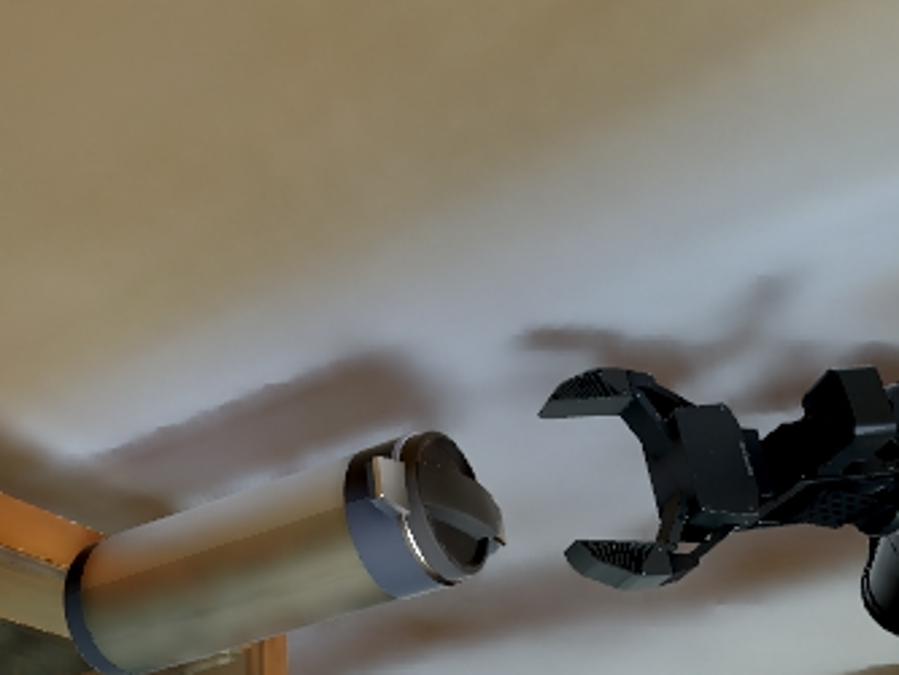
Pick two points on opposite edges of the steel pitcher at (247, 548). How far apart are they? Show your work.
Real span ≈ 10.2 cm
Opposite edges: (232, 494), (273, 636)
Apparent span = √((273 - 232)² + (636 - 494)²) = 148 px
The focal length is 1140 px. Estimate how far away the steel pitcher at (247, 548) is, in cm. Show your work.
Distance = focal length · real span / apparent span = 1140 · 10.2 / 148 = 78.6 cm
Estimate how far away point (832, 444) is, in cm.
72.8
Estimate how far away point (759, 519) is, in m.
0.817
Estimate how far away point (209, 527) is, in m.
0.787
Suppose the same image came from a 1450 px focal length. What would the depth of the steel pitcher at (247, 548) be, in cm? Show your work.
Distance = focal length · real span / apparent span = 1450 · 10.2 / 148 = 99.9 cm
